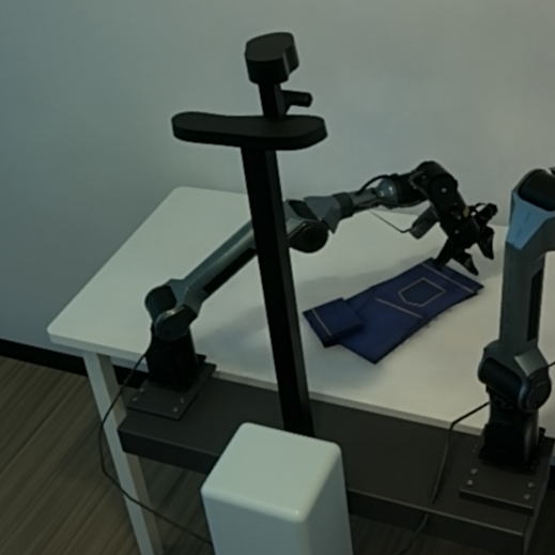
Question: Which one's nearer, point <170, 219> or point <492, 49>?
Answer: Point <492, 49>

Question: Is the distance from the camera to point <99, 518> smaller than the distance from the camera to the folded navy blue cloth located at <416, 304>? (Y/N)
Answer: N

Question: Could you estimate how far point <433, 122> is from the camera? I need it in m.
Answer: ~2.12 meters

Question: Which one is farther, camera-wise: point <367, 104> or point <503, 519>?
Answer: Point <367, 104>

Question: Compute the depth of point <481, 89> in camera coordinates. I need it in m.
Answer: ~2.04 meters

